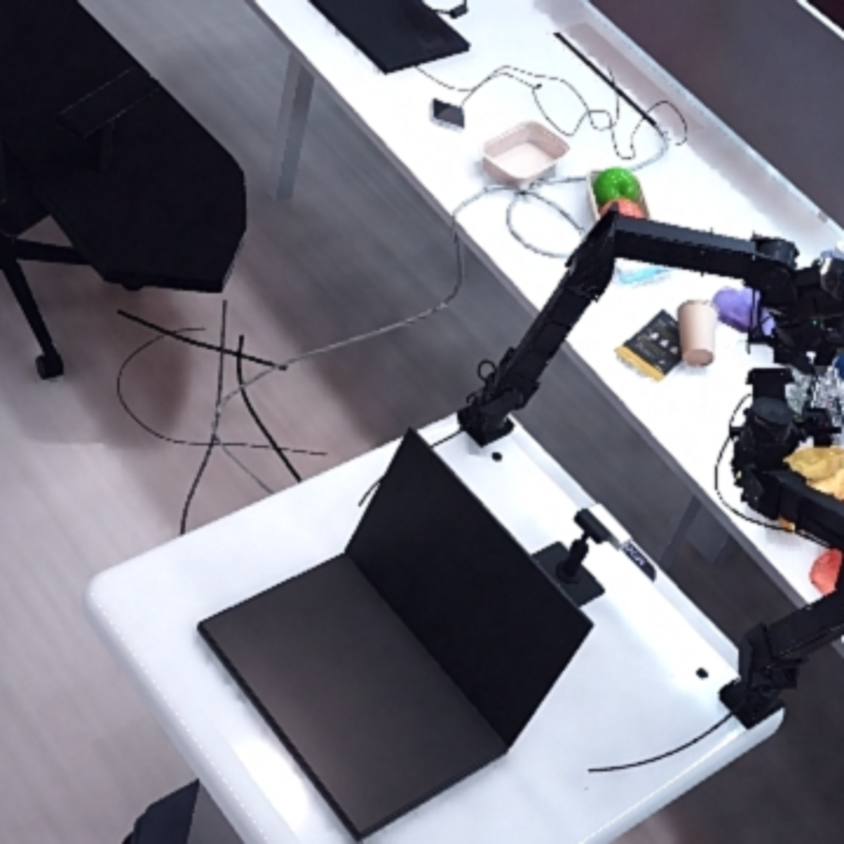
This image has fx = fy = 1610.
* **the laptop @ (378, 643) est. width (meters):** 0.41
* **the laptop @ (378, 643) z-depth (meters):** 2.24
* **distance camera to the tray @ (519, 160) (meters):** 3.07
